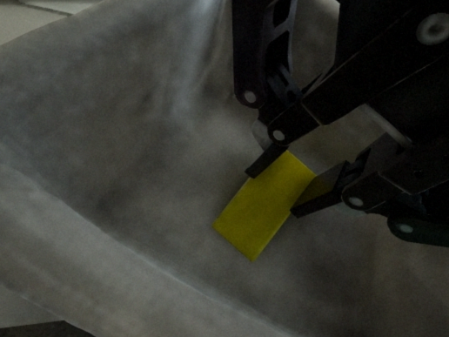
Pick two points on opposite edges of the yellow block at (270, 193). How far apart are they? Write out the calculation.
Real size ≈ 5.9 cm
Edges: (231, 244), (298, 159)
Apparent size = √((298 - 231)² + (244 - 159)²) = 108 px
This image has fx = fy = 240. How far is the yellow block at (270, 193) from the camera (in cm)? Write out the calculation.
Distance from the camera = focal length · real size / apparent size = 240 · 5.9 / 108 = 13.1 cm
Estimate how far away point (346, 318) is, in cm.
12.8
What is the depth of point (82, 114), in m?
0.066
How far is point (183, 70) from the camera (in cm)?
11.6
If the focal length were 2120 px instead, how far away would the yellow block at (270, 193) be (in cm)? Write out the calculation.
Distance from the camera = focal length · real size / apparent size = 2120 · 5.9 / 108 = 115.8 cm
